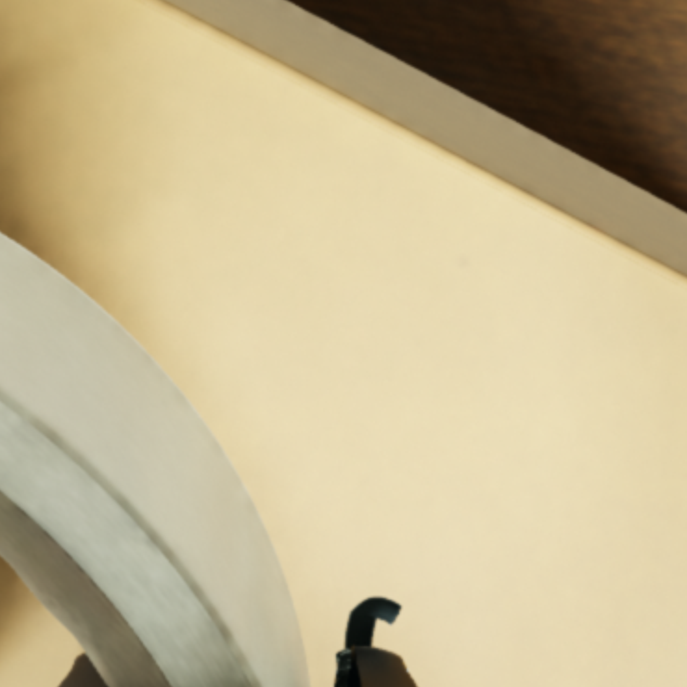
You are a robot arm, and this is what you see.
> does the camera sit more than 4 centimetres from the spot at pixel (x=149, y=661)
yes
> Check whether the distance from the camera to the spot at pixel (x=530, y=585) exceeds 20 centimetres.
no
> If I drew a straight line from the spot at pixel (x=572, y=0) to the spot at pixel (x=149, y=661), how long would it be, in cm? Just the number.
16.8
